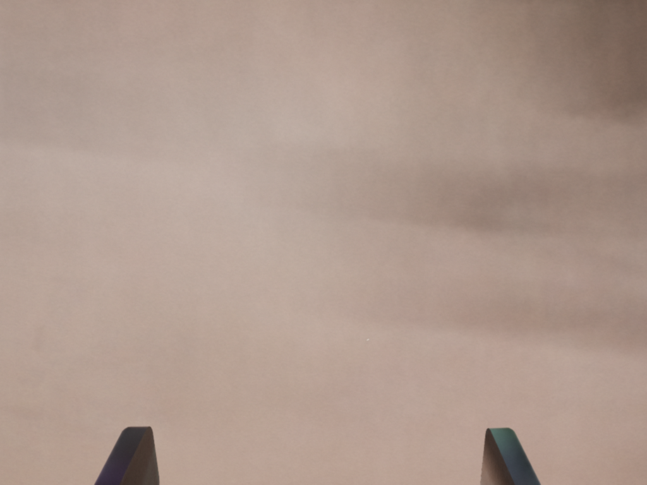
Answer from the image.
(1) In terms of distance from the camera, does pixel [148, 464] exceed pixel [9, 347]?
Solution: no
(2) Is the distance from the camera to pixel [489, 449] greater than the distance to pixel [298, 90]?
Solution: no
(3) Which lies at the greater depth: pixel [83, 86] or pixel [133, 403]?
Solution: pixel [133, 403]
(4) What distance separates pixel [423, 308] from the camera?
Solution: 35.0 centimeters
